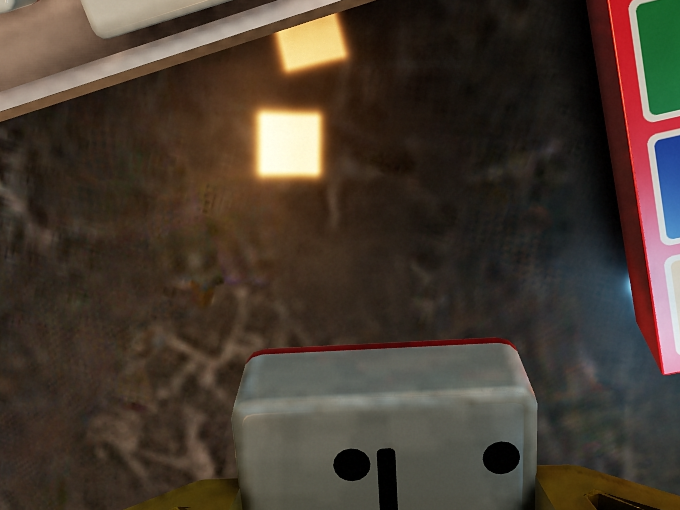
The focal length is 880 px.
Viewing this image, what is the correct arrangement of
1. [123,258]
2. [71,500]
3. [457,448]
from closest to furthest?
[457,448]
[123,258]
[71,500]

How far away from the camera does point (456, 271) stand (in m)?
0.168

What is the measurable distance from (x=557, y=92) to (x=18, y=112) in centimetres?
8.8

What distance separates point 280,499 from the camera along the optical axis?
8.5 centimetres

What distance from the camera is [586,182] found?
159 millimetres

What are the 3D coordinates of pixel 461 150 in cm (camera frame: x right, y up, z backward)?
(2.2, 1.9, -15.8)

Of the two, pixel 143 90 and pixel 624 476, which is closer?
pixel 143 90

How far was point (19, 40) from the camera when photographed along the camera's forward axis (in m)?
0.156

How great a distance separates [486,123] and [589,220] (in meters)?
0.027

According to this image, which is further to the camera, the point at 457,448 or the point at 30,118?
the point at 30,118

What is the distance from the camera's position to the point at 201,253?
171mm

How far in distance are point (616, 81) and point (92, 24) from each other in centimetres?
8.2

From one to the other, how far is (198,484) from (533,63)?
0.319ft

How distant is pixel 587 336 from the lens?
17.1cm

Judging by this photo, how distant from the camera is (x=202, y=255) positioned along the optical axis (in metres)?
0.171

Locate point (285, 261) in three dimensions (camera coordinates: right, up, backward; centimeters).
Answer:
(-1.1, -0.1, -17.0)

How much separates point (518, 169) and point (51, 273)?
0.093 m

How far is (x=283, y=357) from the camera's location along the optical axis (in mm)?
91

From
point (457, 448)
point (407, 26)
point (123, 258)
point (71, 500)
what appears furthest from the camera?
point (71, 500)

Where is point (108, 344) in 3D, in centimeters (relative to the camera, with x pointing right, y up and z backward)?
(-4.7, -1.8, -18.0)

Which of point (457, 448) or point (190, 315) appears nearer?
point (457, 448)

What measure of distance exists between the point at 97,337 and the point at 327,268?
0.050 metres

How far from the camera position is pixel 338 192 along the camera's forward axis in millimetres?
163
